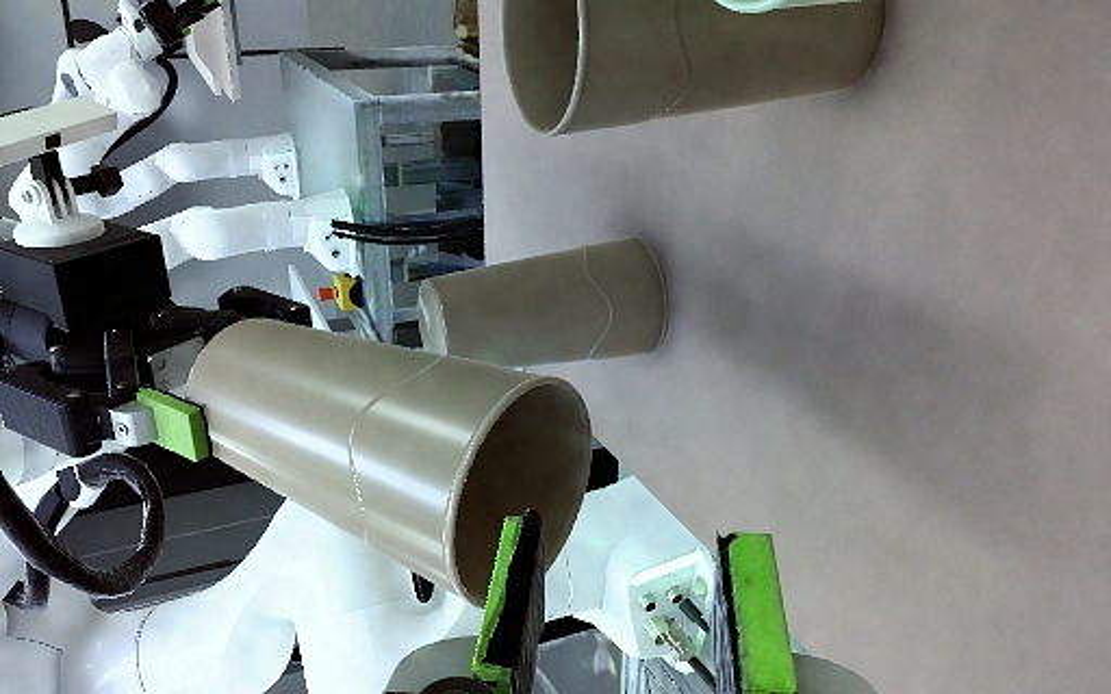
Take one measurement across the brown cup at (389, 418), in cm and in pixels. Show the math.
Actual span ~ 17.2 cm
Opposite edges: (227, 325), (573, 524)
Span in pixels = sqrt((573 - 227)**2 + (524 - 325)**2) = 399 px
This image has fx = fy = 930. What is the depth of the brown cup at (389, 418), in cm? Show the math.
Depth = focal length * actual span / span in pixels = 930 * 17.2 / 399 = 40.1 cm
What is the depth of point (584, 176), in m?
0.747
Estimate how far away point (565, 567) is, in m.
0.879
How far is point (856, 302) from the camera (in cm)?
47.5
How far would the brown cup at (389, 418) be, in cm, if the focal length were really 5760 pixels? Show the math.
Depth = focal length * actual span / span in pixels = 5760 * 17.2 / 399 = 248.3 cm
